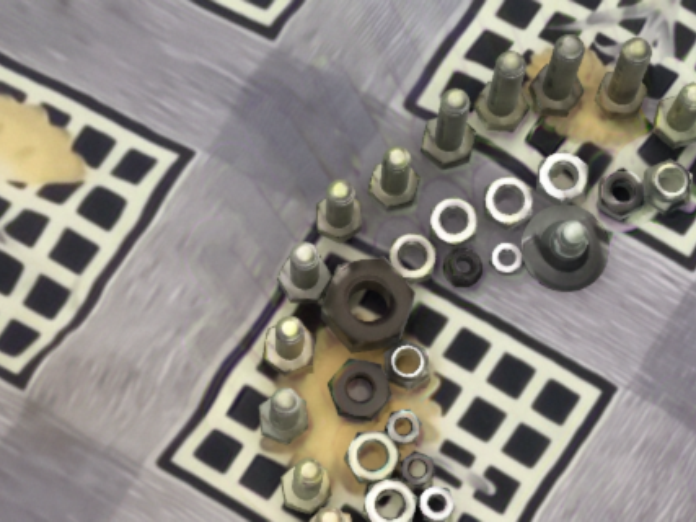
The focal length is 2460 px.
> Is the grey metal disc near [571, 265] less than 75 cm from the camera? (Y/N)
N.
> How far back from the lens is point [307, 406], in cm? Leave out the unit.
94.5
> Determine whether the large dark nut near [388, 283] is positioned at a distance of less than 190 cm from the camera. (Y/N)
Y.
